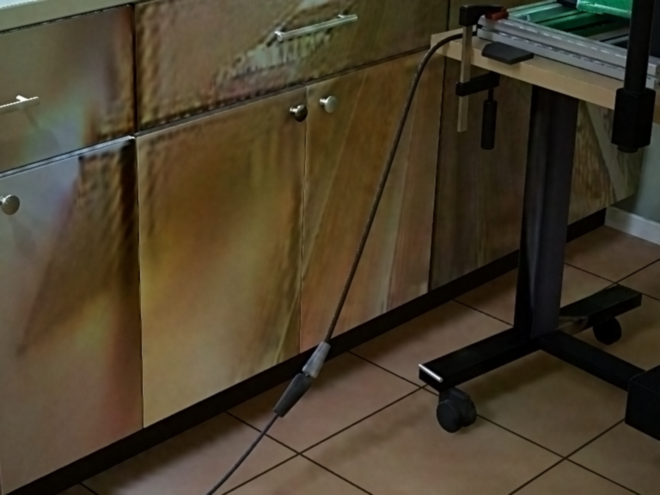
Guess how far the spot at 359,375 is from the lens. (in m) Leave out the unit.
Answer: 2.98
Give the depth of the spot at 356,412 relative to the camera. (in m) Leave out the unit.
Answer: 2.85
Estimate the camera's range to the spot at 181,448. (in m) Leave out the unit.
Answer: 2.71
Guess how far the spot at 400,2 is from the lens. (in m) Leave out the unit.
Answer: 2.69
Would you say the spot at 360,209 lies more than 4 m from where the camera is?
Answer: No.
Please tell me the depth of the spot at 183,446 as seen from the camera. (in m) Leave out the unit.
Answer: 2.72
